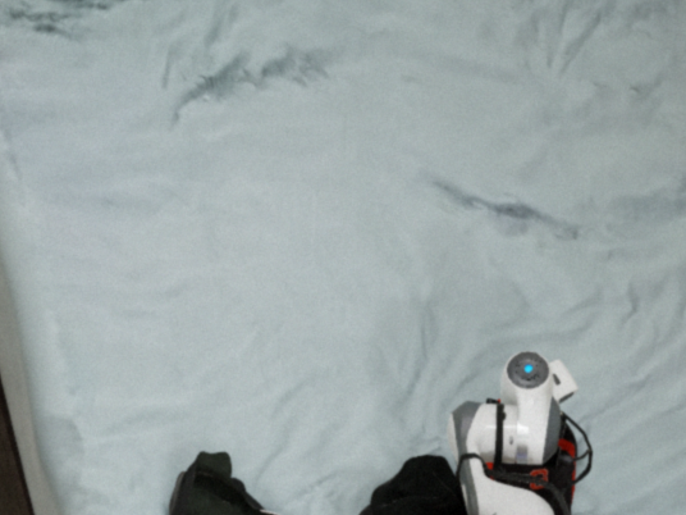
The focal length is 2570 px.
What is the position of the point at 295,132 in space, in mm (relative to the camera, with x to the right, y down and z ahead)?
(-90, -234, 4813)

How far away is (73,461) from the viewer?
449.7cm

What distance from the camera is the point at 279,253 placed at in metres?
4.715

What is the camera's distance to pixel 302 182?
4780 millimetres

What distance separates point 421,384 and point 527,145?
0.543m

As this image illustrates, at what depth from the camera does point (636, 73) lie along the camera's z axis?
5009 mm

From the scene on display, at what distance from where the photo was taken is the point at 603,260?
4810 millimetres

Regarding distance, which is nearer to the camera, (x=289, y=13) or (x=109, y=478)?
(x=109, y=478)

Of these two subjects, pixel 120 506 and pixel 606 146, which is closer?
pixel 120 506

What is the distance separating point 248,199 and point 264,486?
0.555 meters

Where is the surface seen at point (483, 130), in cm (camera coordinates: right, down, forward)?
(26.7, -24.3, 489.6)

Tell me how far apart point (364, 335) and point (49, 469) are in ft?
2.046

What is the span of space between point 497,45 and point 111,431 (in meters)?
1.102

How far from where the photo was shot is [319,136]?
15.818 feet

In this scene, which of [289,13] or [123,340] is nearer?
[123,340]

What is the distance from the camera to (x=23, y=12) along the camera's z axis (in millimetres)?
4818

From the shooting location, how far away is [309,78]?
4866mm

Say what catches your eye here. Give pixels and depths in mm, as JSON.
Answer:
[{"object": "black cap", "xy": [219, 513], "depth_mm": 4485}]
